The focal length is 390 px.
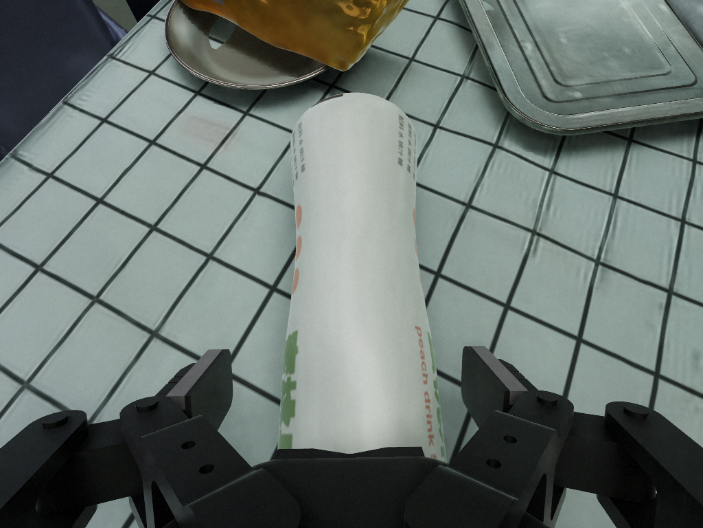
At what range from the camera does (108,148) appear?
232 millimetres

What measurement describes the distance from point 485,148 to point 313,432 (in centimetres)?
18.8

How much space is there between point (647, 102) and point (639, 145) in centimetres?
3.5

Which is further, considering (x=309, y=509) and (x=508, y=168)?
(x=508, y=168)

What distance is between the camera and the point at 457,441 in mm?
171

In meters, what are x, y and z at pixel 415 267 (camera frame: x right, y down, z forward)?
(0.026, 0.001, 0.156)

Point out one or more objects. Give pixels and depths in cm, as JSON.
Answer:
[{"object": "white bottle", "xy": [330, 370], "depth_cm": 12.6}]

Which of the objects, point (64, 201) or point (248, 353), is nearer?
point (248, 353)

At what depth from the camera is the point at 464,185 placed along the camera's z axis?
22.3 cm

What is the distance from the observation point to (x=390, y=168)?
16.3 cm

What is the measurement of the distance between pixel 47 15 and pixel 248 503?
1.651 feet

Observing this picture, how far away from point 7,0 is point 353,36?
34.5cm

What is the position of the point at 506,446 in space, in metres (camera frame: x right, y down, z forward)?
(0.029, 0.034, 0.073)

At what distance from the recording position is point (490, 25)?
0.817ft

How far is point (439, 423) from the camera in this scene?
0.133m

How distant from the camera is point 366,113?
16.6cm

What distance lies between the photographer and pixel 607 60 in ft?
0.857

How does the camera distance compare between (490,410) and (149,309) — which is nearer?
(490,410)
